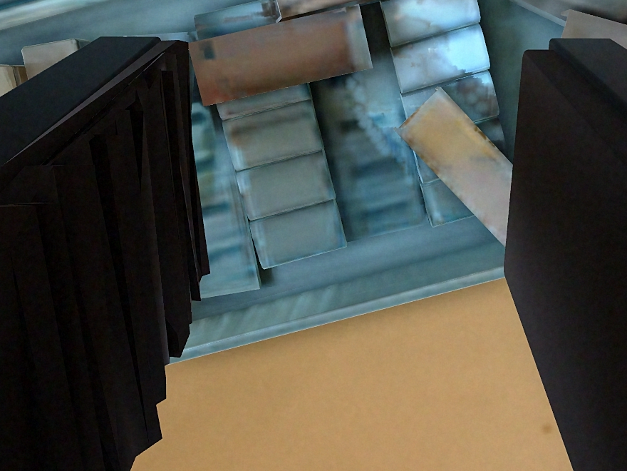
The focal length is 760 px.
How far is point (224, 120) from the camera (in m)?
0.153
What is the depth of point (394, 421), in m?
0.173
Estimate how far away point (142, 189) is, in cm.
6.3
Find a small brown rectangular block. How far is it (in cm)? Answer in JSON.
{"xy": [335, 51], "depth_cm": 14.2}
